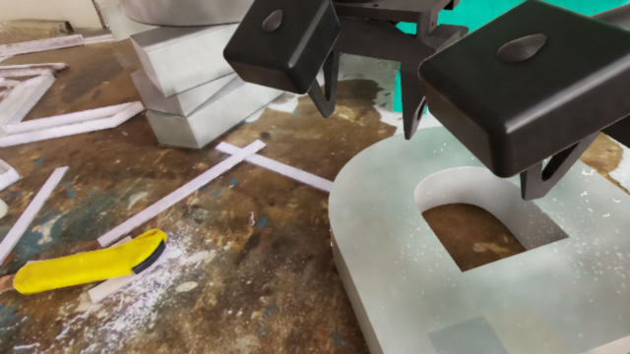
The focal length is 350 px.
Input: In this picture, how far from the camera is the surface at (538, 290) (cm)? No need to be exact. Format: JSON
Output: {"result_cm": 23}
Input: Does the camera see the yellow utility knife at (74, 267) at a greater distance than the long white strip at (35, 203)? Format: JSON
Output: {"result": false}
Input: Tell me how far it is between the long white strip at (35, 203) and the surface at (176, 108). Give it in cm. No need to be exact. Format: JSON
Output: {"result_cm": 21}
Input: Check: the surface at (567, 111) nearer than 5 cm to camera? Format: JSON
Output: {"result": false}
Input: I'd like the distance from the camera to the surface at (405, 263). Give it in cm. No need to be exact. Format: JSON
Output: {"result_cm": 26}
Input: The surface at (232, 13) or the surface at (588, 288), farther from camera? Format: JSON
Output: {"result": "surface at (232, 13)"}
